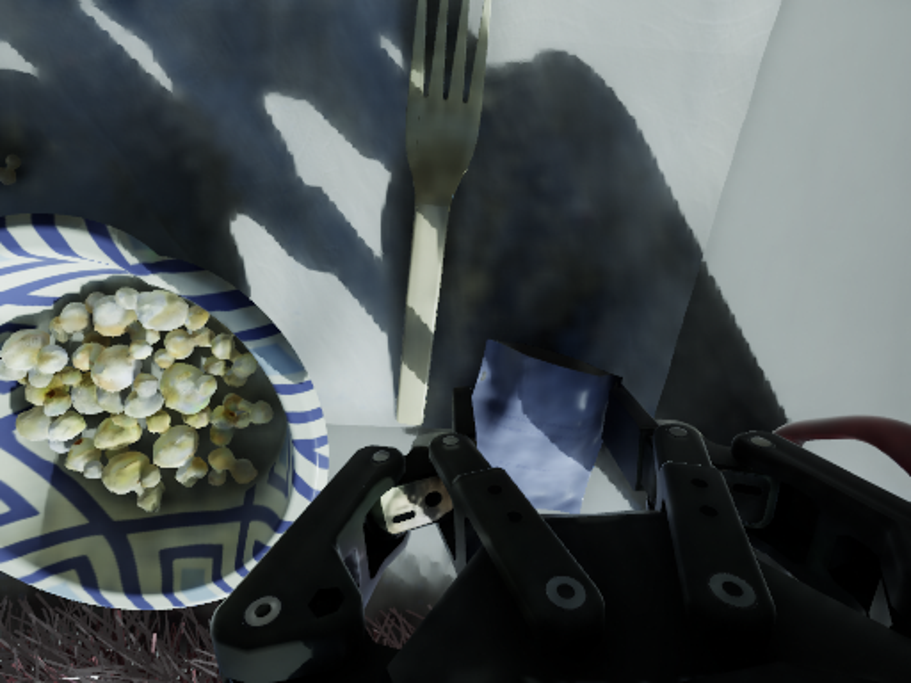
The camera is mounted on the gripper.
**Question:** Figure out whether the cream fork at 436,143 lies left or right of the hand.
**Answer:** left

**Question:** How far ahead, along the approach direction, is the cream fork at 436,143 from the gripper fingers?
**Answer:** 0.011 m

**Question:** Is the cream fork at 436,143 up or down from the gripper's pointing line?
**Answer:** up

